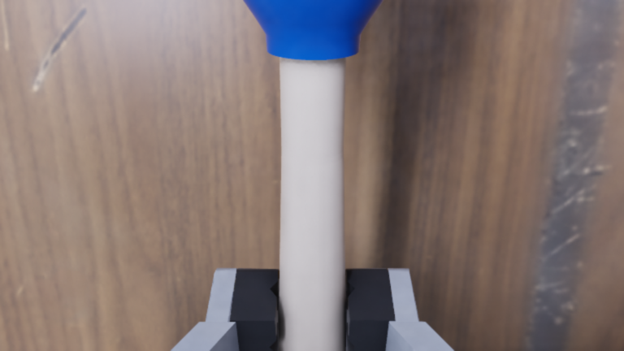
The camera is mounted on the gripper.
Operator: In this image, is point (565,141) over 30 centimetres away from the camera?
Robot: Nope
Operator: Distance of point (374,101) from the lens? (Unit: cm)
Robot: 22.5 centimetres
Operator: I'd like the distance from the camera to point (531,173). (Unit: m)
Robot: 0.234 metres
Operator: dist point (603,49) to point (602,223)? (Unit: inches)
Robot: 2.8 inches
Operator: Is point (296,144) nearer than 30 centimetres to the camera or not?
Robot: Yep
